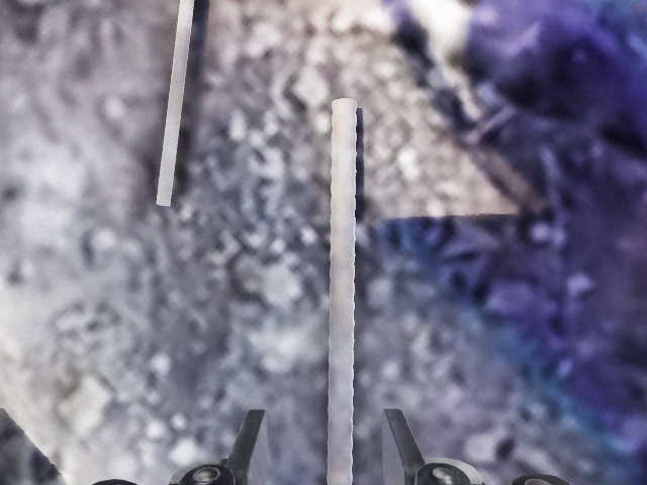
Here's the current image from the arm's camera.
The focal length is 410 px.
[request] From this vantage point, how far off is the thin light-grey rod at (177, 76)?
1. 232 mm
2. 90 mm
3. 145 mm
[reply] 3
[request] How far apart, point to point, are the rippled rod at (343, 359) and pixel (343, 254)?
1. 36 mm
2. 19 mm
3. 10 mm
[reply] 1
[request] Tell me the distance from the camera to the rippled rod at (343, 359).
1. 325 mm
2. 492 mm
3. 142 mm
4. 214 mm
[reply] 3
